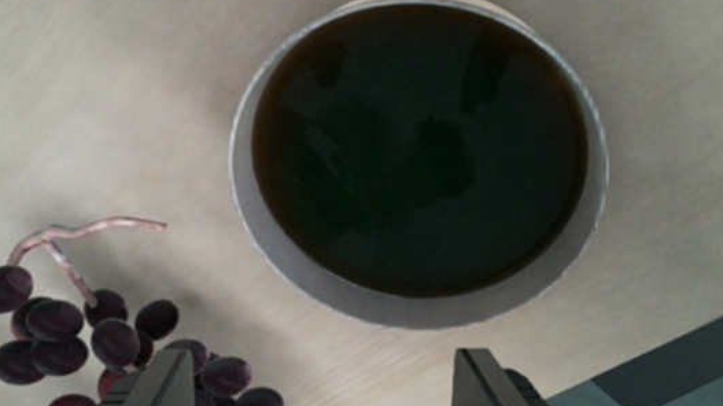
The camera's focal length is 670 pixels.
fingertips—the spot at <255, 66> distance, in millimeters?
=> approx. 144 mm
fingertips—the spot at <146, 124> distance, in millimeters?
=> approx. 165 mm
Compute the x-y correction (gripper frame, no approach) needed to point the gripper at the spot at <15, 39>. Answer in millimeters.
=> left by 114 mm, then up by 86 mm
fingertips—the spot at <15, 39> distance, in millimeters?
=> approx. 197 mm
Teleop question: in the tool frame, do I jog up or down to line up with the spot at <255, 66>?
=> up
